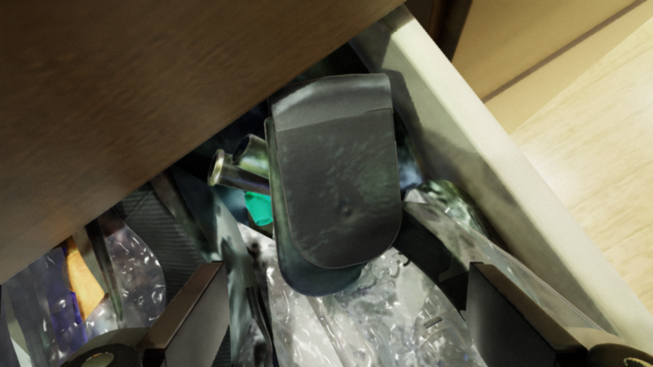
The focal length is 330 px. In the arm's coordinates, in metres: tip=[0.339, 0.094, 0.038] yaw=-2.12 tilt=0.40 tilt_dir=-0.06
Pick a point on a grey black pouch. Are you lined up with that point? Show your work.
Grey black pouch: at (345, 127)
Spot straight below the gripper: (360, 264)
Error right in the image ≈ -0.002 m
Error up in the image ≈ 0.057 m
Image right, in the arm's axes = (cos(yaw), sin(yaw)) = (cos(-2.12), sin(-2.12)) = (-0.522, -0.853)
Image up, in the arm's axes = (-sin(yaw), cos(yaw)) = (0.853, -0.522)
Move = error right * image right + error up * image up = -0.002 * (-0.522, -0.853) + 0.057 * (0.853, -0.522) = (0.050, -0.028) m
New position = tip + move = (0.339, 0.094) + (0.050, -0.028) = (0.389, 0.066) m
Length of the move = sqrt(0.050^2 + (-0.028)^2) = 0.057 m
Lined up (within 0.02 m)? 0.057 >= 0.02, so no
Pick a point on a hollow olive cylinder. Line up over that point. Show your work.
Hollow olive cylinder: at (252, 156)
Spot straight below the gripper: (360, 264)
Error right in the image ≈ -0.040 m
Error up in the image ≈ 0.046 m
Image right, in the arm's axes = (cos(yaw), sin(yaw)) = (cos(-2.12), sin(-2.12)) = (-0.522, -0.853)
Image up, in the arm's axes = (-sin(yaw), cos(yaw)) = (0.853, -0.522)
Move = error right * image right + error up * image up = -0.040 * (-0.522, -0.853) + 0.046 * (0.853, -0.522) = (0.060, 0.010) m
New position = tip + move = (0.339, 0.094) + (0.060, 0.010) = (0.399, 0.104) m
Length of the move = sqrt(0.060^2 + 0.010^2) = 0.061 m
Lined up before the move (within 0.02 m)? 0.061 >= 0.02, so no
